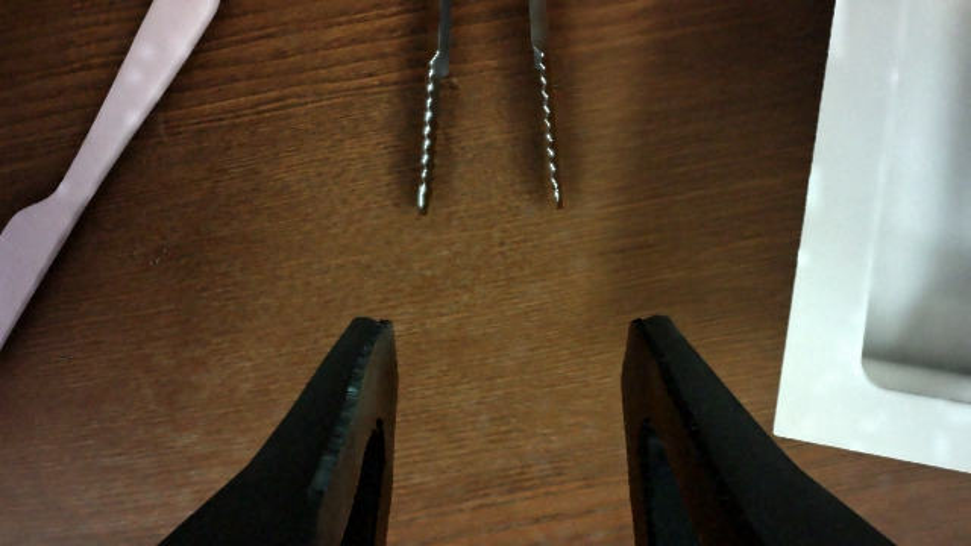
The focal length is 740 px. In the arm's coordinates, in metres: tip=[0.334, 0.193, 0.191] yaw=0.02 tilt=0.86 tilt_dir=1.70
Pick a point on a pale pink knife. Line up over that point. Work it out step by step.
Pale pink knife: at (50, 225)
Where the gripper would land: (547, 352)
Error right in the picture ≈ -0.169 m
Error up in the picture ≈ 0.043 m
Picture right, in the arm's axes = (cos(yaw), sin(yaw)) = (cos(0.02), sin(0.02)) = (1.000, 0.020)
Picture up, in the arm's axes = (-sin(yaw), cos(yaw)) = (-0.020, 1.000)
Move = error right × picture right + error up × picture up = -0.169 × (1.000, 0.020) + 0.043 × (-0.020, 1.000) = (-0.170, 0.040) m
Target = tip + move = (0.334, 0.193) + (-0.170, 0.040) = (0.164, 0.233) m
Length of the move = √((-0.170)² + 0.040²) = 0.175 m
Lined up to begin with (within 0.02 m)? 0.175 ≥ 0.02, so no
